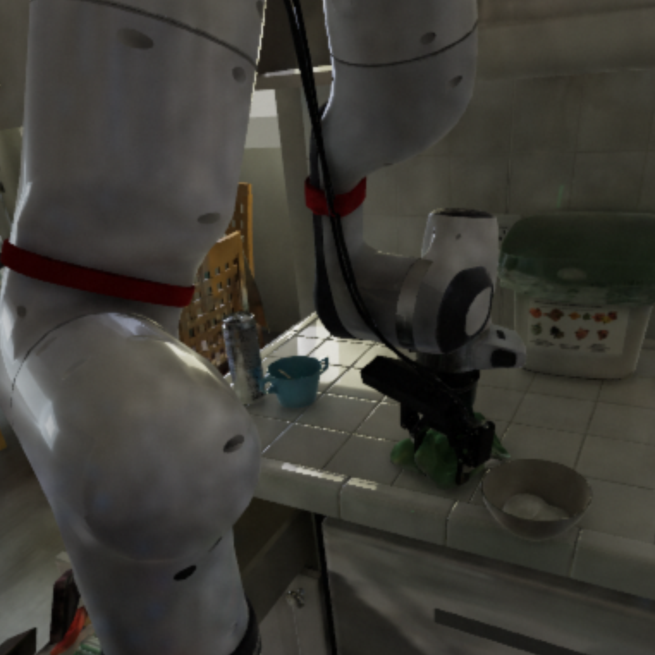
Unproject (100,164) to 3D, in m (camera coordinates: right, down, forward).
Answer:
(-0.104, -0.070, 0.309)

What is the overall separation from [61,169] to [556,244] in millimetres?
906

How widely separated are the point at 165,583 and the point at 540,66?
0.78 m

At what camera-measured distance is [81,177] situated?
311 mm

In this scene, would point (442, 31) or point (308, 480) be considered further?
point (308, 480)

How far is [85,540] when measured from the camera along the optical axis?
312mm

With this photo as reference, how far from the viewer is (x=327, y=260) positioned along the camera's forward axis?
67.5 centimetres

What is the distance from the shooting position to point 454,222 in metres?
0.70

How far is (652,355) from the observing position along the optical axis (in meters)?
1.18

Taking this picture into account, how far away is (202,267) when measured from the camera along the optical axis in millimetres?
2180

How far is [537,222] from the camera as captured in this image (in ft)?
3.83

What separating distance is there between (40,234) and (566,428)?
835mm

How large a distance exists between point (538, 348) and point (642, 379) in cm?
18.0

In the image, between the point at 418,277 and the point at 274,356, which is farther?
the point at 274,356

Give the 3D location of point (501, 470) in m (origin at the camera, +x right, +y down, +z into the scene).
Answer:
(0.220, 0.186, 0.786)

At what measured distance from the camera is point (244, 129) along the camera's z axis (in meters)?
0.36

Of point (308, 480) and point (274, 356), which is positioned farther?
point (274, 356)
